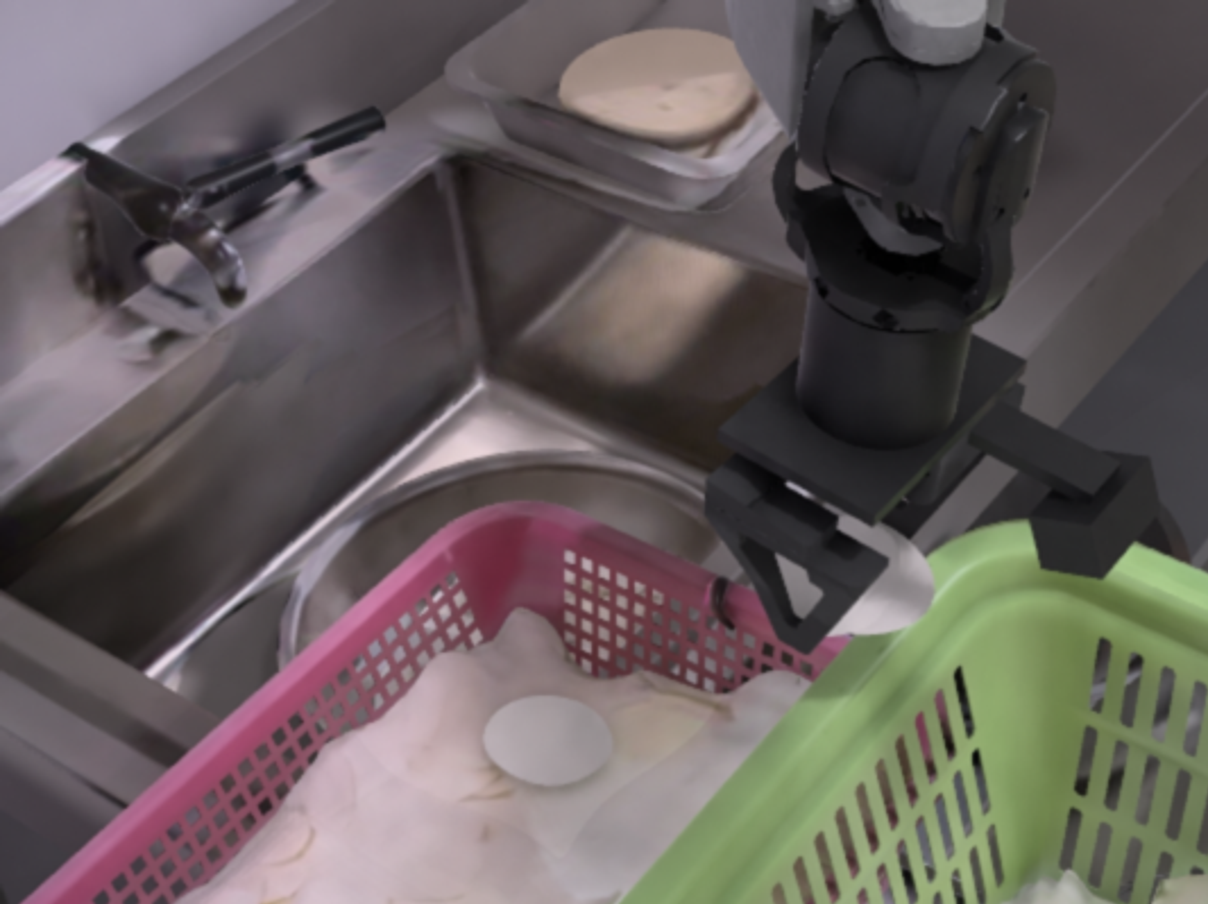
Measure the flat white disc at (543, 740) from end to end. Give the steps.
True size ~ 6.3 cm
Edges: (483, 740), (611, 740)
Size in pixels = 611 - 483 = 128 px
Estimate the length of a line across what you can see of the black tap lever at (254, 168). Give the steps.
True size ~ 14.3 cm
Edges: (184, 199), (382, 115)
Size in pixels = sqrt((382 - 184)**2 + (199 - 115)**2) = 215 px
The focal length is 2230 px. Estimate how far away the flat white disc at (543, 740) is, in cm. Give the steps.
Depth = focal length * true size / size in pixels = 2230 * 6.3 / 128 = 109.8 cm
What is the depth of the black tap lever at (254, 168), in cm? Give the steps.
Depth = focal length * true size / size in pixels = 2230 * 14.3 / 215 = 148.3 cm
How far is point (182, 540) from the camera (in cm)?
158.2
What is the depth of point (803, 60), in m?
0.73
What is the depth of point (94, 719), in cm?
127.3
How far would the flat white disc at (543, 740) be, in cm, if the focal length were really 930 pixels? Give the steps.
Depth = focal length * true size / size in pixels = 930 * 6.3 / 128 = 45.8 cm
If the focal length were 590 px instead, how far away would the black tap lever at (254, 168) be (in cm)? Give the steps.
Depth = focal length * true size / size in pixels = 590 * 14.3 / 215 = 39.2 cm
